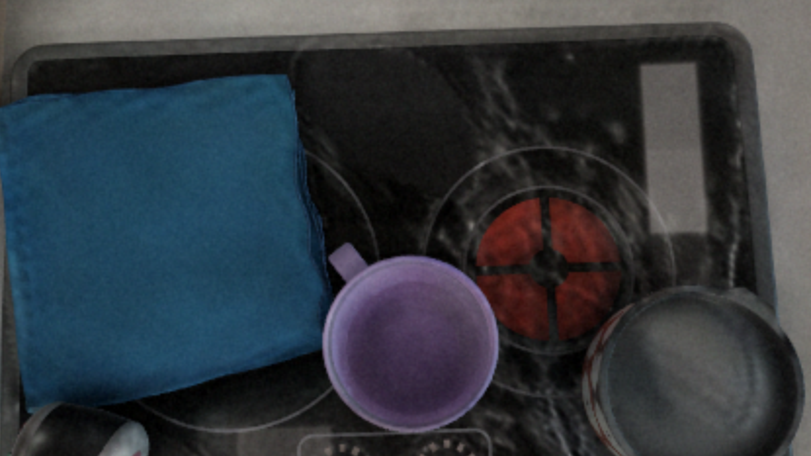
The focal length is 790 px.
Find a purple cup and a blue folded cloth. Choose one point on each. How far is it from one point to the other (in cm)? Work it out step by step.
Purple cup: pixel (391, 347), depth ≈ 27.6 cm
Blue folded cloth: pixel (104, 208), depth ≈ 27.7 cm
Difference in the image plane ≈ 11.3 cm
Depth difference = 27.7 − 27.6 = 0.1 cm
Total distance = √(difference in the image plane² + depth difference²) = √(11.3² + 0.1²) = 11.3 cm
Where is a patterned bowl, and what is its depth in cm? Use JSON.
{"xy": [593, 355], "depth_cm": 26.3}
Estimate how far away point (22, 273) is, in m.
0.28
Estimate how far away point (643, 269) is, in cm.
28.1
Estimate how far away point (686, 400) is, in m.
0.25
